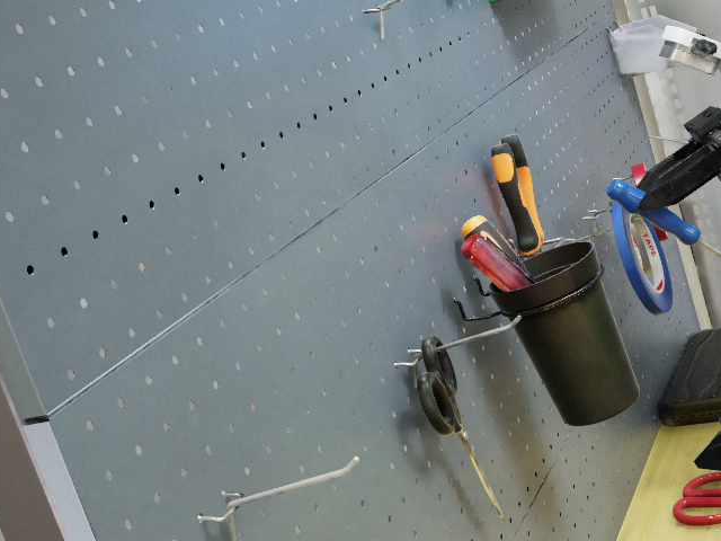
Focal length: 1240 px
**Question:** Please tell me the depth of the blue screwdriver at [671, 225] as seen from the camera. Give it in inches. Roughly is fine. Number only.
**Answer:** 42

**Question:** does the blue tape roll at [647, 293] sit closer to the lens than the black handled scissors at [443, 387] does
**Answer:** nope

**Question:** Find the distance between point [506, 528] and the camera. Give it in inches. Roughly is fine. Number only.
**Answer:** 37

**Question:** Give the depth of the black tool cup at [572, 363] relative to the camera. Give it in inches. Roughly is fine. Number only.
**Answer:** 36

